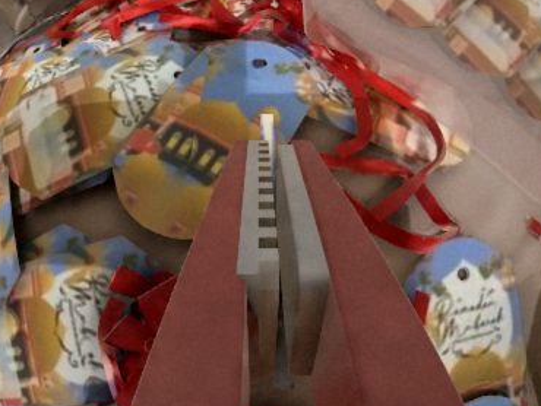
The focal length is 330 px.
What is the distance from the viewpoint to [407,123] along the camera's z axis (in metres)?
0.14

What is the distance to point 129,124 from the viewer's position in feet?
0.41

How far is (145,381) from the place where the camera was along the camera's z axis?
0.02 meters

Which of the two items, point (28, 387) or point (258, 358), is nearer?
point (258, 358)

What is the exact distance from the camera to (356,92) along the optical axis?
136 mm

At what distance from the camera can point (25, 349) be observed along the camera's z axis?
91 mm

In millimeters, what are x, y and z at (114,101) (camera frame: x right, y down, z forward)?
(-68, -44, 127)

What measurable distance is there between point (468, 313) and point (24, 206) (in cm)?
18.8

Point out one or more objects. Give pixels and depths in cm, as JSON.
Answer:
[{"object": "gift tag", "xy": [88, 98], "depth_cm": 12.5}]

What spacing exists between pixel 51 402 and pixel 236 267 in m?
0.11

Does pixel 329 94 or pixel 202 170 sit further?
pixel 329 94

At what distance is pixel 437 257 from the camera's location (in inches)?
4.54

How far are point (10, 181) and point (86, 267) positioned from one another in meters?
0.06

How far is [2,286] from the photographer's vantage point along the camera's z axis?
9.5cm

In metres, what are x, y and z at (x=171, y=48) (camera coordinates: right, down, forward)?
(-0.047, -0.074, 0.141)

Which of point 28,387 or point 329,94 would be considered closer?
point 28,387

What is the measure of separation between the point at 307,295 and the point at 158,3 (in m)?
0.18

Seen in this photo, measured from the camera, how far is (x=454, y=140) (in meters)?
0.14
